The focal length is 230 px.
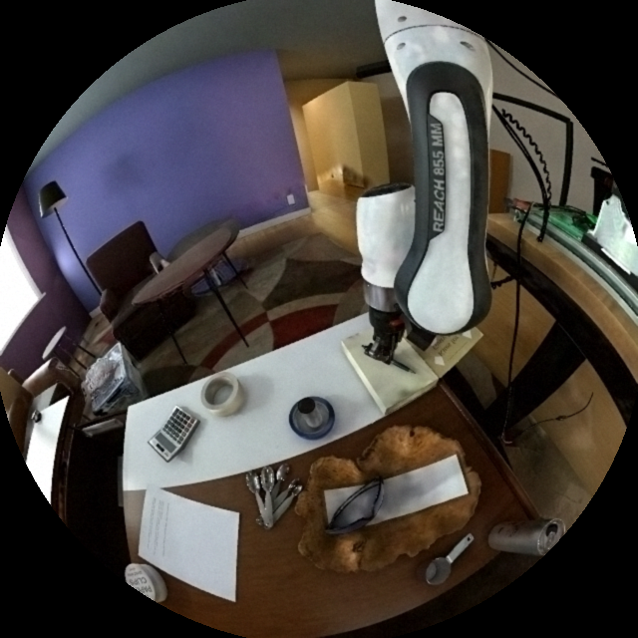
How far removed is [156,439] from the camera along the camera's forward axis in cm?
41.1

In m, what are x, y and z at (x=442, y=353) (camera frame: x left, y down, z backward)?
(-0.273, 0.076, -0.444)

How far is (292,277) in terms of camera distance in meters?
1.64

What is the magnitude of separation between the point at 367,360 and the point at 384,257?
281mm

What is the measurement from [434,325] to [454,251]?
0.233 ft

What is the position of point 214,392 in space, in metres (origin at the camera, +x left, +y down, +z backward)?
(0.271, 0.191, -0.522)

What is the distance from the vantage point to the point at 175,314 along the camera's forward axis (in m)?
1.38

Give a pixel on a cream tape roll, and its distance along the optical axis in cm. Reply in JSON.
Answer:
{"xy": [217, 383], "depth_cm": 52.4}

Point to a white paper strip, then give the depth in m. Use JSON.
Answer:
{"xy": [435, 478], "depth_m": 0.287}

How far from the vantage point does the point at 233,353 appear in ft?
3.89

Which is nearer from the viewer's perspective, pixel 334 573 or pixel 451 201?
pixel 451 201

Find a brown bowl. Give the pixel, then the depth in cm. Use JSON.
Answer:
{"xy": [418, 527], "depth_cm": 22.8}

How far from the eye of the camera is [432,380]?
41.9 centimetres

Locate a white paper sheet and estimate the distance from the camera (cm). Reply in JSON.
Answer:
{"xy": [189, 534], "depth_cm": 25.6}

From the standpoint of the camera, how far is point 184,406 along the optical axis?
50.8cm

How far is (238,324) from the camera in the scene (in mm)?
1361

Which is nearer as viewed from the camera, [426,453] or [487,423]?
[426,453]

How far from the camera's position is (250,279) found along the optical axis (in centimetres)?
174.7

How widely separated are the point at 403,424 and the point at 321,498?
0.706 feet

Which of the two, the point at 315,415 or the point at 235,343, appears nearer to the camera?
the point at 315,415

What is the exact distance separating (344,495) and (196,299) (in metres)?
1.83
